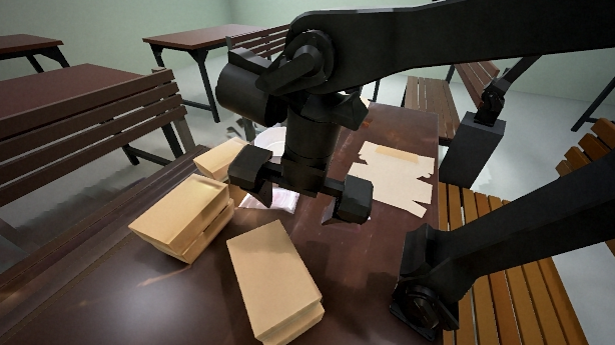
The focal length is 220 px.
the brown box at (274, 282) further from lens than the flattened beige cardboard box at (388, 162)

no

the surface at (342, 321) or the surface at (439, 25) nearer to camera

That would be the surface at (439, 25).

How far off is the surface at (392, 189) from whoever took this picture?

Roughly 54.0 centimeters from the viewpoint.

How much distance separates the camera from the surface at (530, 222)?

17.2 centimeters.

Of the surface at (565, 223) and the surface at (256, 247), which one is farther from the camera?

The surface at (256, 247) is farther.

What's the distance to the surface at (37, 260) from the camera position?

Estimated at 71.9 centimeters.

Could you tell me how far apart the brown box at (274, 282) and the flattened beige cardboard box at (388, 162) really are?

46.1 centimeters or so.

